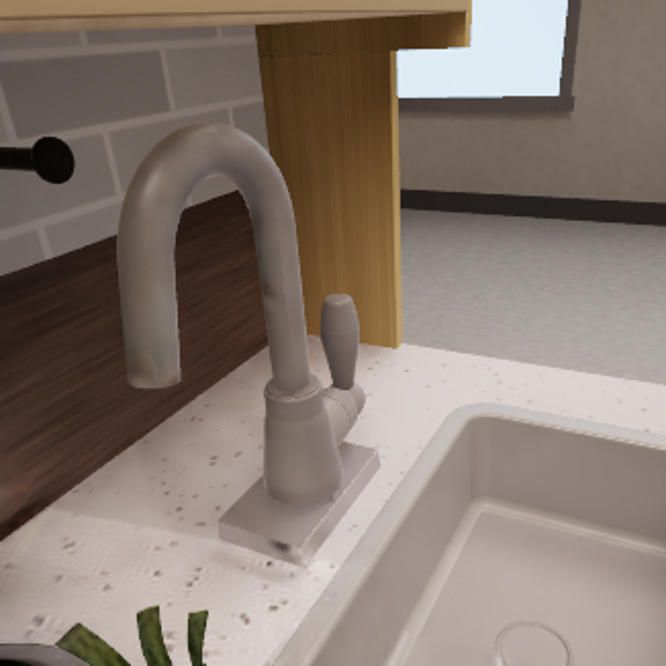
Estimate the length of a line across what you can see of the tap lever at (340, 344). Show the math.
Physical span ≈ 5.6 cm
Edge pixels: (340, 294), (340, 389)
Span in pixels = 389 - 294 = 95 px
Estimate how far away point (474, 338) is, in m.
1.946
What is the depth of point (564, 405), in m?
0.430
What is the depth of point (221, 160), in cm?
22.9
